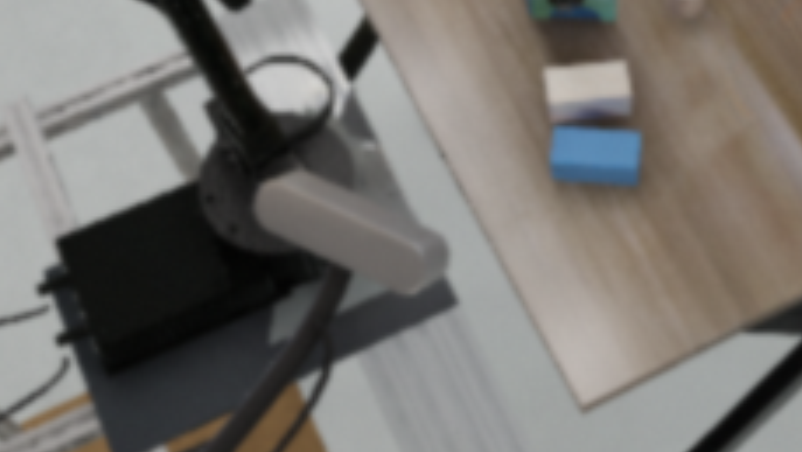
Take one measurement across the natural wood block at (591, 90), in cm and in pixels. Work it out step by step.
Real span ≈ 6.0 cm
Endpoints: (546, 95), (630, 87)
Apparent span = √((630 − 546)² + (95 − 87)²) = 84 px
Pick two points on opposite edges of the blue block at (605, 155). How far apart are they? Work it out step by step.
Real span ≈ 6.3 cm
Endpoints: (550, 152), (640, 158)
Apparent span = √((640 − 550)² + (158 − 152)²) = 90 px
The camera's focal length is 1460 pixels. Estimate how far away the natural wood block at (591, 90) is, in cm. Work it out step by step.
Depth = focal length × real span / apparent span = 1460 × 6.0 / 84 = 104.3 cm
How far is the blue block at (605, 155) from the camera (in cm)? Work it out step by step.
Depth = focal length × real span / apparent span = 1460 × 6.3 / 90 = 102.2 cm
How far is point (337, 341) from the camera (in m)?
0.99
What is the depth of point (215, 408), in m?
0.97
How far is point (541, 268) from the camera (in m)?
1.02
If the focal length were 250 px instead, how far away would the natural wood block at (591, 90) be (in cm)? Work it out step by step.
Depth = focal length × real span / apparent span = 250 × 6.0 / 84 = 17.9 cm
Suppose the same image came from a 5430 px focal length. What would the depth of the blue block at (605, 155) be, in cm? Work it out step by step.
Depth = focal length × real span / apparent span = 5430 × 6.3 / 90 = 380.1 cm
